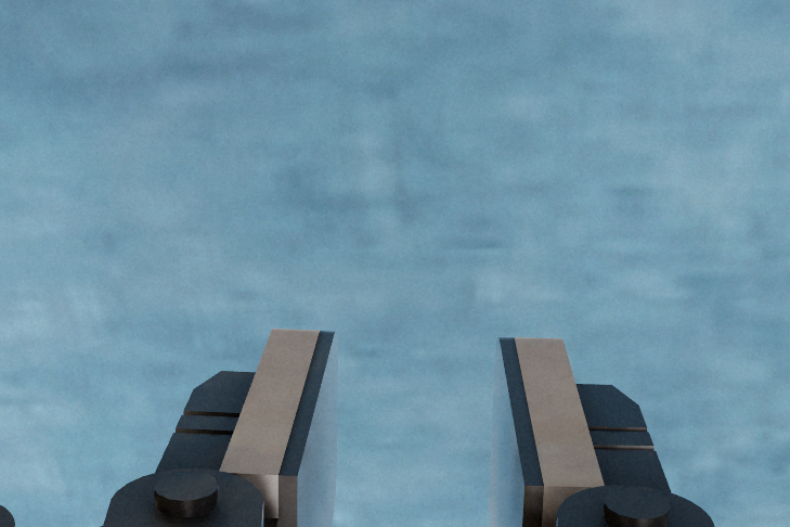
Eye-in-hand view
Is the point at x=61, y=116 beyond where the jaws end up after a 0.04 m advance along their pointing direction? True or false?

true

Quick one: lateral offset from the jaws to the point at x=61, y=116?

It's 0.057 m left.

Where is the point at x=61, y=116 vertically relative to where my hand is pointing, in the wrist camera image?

Move 0.015 m up.

